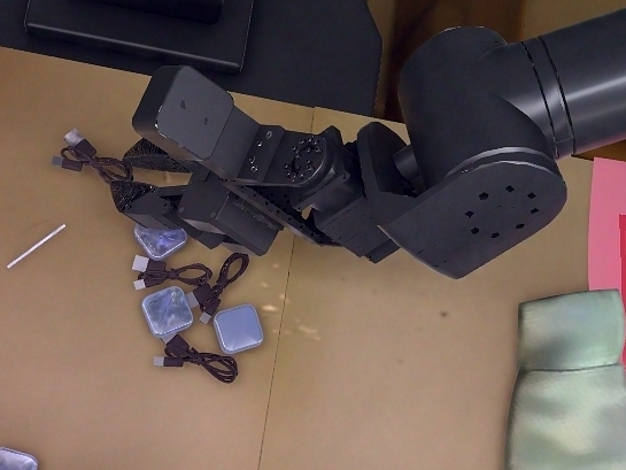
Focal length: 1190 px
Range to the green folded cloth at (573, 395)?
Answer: Maybe 1.003 m.
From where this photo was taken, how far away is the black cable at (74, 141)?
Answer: Around 0.945 m.
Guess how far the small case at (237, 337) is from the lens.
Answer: 0.971 m from the camera.
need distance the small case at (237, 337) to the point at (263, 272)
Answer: Approximately 0.062 m.
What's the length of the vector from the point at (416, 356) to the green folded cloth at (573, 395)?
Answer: Just about 0.136 m.
